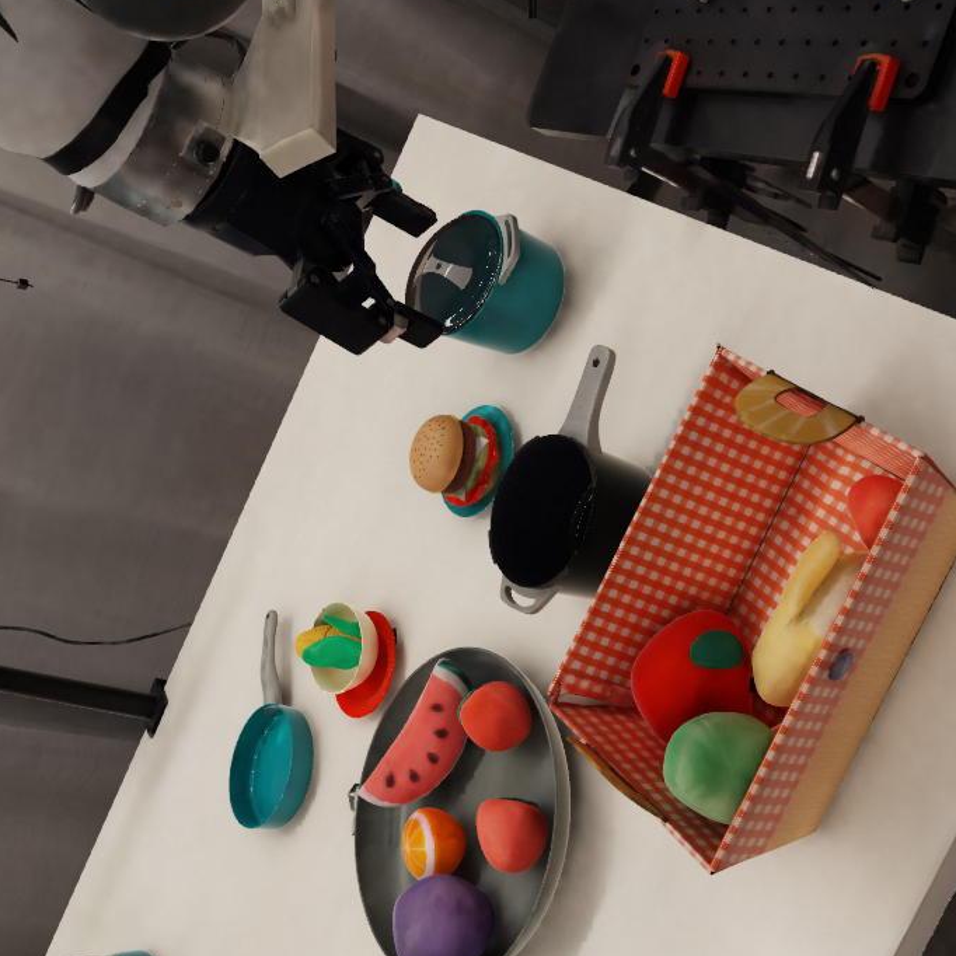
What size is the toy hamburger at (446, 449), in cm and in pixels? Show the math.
Actual span ≈ 7.9 cm
Edges: (416, 434), (497, 476)
Span in pixels = √((497 - 416)² + (476 - 434)²) = 91 px
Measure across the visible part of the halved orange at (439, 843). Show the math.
Actual span ≈ 5.0 cm
Edges: (402, 843), (466, 843)
Span in pixels = 466 - 402 = 64 px
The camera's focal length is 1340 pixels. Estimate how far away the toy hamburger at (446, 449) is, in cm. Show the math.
Distance from the camera = focal length × actual span / span in pixels = 1340 × 7.9 / 91 = 116.3 cm
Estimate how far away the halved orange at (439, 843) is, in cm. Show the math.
Distance from the camera = focal length × actual span / span in pixels = 1340 × 5.0 / 64 = 104.7 cm
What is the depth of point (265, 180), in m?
0.728
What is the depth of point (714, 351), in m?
1.001
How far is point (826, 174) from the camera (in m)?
0.858
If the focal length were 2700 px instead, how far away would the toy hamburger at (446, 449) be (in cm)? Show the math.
Distance from the camera = focal length × actual span / span in pixels = 2700 × 7.9 / 91 = 234.4 cm
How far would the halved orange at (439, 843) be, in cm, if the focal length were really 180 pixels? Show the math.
Distance from the camera = focal length × actual span / span in pixels = 180 × 5.0 / 64 = 14.1 cm
